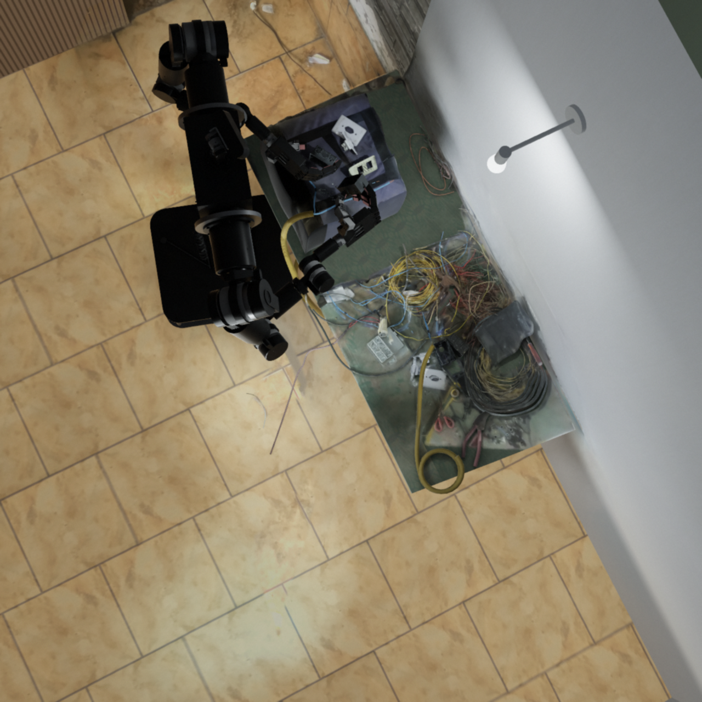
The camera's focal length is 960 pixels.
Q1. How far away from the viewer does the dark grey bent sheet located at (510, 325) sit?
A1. 13.2 ft or so.

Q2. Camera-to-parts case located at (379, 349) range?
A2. The camera is 13.2 ft from the parts case located at (379, 349).

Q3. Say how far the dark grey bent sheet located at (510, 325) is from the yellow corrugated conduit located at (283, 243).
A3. Around 3.3 ft.

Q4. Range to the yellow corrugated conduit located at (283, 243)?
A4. It's roughly 12.4 ft from the lens.

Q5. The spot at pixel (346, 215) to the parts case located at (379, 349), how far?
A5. Close to 2.6 ft.

